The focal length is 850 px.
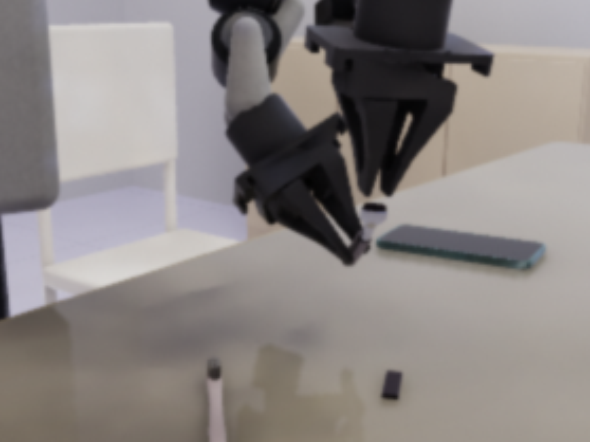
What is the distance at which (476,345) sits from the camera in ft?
2.19

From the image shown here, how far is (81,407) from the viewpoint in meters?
0.56

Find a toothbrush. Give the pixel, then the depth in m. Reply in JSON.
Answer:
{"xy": [218, 436], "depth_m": 0.506}

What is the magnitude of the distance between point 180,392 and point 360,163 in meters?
0.20

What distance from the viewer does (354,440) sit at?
1.715 feet

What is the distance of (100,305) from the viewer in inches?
29.51

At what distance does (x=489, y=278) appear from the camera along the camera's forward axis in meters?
0.83

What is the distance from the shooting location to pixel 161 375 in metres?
0.61

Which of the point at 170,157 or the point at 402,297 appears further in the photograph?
the point at 170,157

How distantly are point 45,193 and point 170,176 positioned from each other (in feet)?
3.96

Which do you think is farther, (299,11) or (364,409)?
(299,11)

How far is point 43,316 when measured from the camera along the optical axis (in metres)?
0.72

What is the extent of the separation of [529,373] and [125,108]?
1.43 metres

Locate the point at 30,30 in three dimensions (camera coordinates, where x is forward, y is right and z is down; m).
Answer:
(0.794, -0.244, -0.176)

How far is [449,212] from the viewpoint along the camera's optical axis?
1084 mm

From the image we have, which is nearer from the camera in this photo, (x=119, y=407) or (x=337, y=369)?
(x=119, y=407)

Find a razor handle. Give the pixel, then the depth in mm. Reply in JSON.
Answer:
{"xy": [373, 216], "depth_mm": 615}

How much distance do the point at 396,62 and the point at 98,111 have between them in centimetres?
142.8

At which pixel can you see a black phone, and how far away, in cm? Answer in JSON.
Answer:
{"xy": [531, 250], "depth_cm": 88.9}

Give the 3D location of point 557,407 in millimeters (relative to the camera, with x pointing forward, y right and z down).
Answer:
(568, 175, 124)
